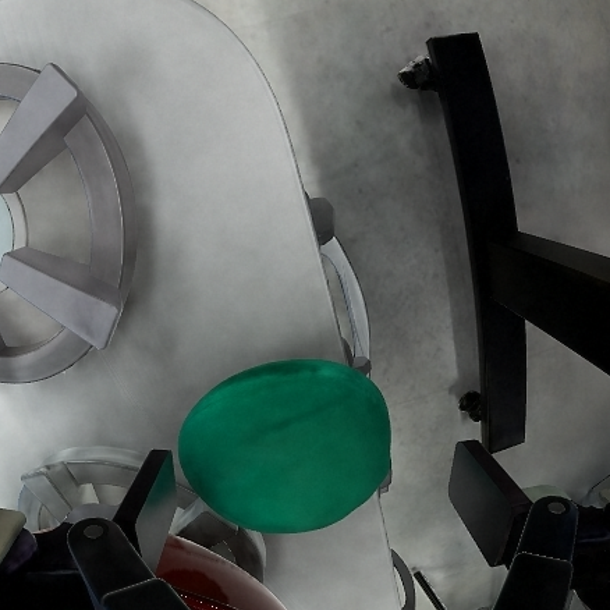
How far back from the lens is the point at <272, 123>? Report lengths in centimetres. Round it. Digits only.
14
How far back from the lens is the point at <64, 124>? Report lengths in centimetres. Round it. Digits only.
12
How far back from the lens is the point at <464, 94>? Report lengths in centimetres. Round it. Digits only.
46
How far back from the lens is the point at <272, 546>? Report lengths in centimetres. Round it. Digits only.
19
